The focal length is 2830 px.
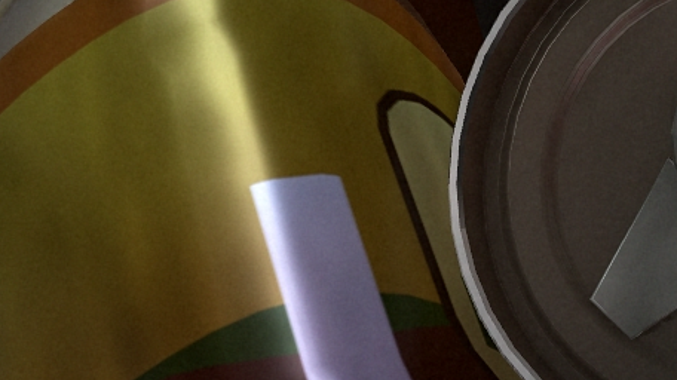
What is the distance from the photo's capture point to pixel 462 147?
0.291 m

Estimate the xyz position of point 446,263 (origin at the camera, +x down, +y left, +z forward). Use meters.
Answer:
(0.008, -0.012, 0.311)

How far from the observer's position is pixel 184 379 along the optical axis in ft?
0.972

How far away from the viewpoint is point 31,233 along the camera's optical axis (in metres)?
0.329

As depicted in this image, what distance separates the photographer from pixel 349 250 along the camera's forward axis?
30.5 centimetres

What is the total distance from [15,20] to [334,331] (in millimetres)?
82

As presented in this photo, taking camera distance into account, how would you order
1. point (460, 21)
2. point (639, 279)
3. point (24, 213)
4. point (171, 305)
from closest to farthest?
point (639, 279) < point (171, 305) < point (24, 213) < point (460, 21)

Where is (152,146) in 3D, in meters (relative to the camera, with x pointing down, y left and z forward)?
(-0.005, 0.021, 0.324)

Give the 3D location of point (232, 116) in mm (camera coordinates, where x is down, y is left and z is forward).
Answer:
(-8, 12, 323)

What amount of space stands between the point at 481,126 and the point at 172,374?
42mm

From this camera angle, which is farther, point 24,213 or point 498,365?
point 24,213

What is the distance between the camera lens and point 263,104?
1.064 ft

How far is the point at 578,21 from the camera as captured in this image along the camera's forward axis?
0.291 meters

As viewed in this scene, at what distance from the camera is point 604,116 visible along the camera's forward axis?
290mm

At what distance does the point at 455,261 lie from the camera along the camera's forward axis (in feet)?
1.027

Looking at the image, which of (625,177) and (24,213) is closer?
(625,177)

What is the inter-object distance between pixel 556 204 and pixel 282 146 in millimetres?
41

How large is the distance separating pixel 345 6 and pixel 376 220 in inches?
1.67

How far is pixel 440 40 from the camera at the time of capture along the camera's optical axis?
0.411 m

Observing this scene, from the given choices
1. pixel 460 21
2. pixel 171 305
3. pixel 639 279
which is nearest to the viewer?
pixel 639 279

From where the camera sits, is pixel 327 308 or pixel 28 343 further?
pixel 28 343
